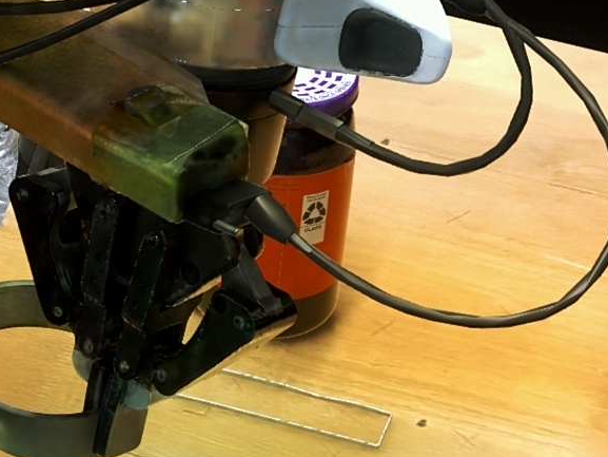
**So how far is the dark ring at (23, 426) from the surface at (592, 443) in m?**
0.31 m

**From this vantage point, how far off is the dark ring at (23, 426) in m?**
1.03 m

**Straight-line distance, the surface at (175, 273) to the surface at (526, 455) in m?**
0.28 m

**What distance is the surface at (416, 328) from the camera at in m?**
1.30 m

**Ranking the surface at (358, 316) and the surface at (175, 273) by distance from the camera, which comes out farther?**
The surface at (358, 316)

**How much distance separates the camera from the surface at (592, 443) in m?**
1.23 m

